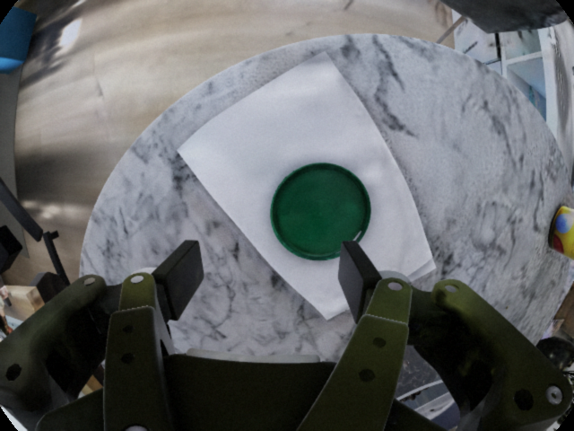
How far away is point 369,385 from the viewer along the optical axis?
0.030 m

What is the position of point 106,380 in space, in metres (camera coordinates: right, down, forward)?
(-0.032, 0.029, 0.026)

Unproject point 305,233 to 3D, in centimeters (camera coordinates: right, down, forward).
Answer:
(1.6, 1.5, 20.5)

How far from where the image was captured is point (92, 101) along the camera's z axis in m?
0.810

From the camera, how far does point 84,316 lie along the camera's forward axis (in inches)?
2.33

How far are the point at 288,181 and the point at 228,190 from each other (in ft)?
0.171

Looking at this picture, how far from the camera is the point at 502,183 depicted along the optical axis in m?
0.201

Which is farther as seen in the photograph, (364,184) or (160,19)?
(160,19)

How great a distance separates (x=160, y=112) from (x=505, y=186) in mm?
1116

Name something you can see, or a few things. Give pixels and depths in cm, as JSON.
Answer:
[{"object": "green lid", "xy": [326, 198], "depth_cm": 19.7}]

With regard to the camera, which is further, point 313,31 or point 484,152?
point 313,31

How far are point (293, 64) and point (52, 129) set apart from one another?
5.116 feet

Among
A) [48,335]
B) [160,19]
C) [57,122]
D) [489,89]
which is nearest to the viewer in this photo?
[48,335]

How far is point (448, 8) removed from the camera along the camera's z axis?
683mm

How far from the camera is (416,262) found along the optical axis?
21.0cm

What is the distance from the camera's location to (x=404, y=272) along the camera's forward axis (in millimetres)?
214

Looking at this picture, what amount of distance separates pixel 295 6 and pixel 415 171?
3.268 ft

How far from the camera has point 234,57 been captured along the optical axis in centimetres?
79.9
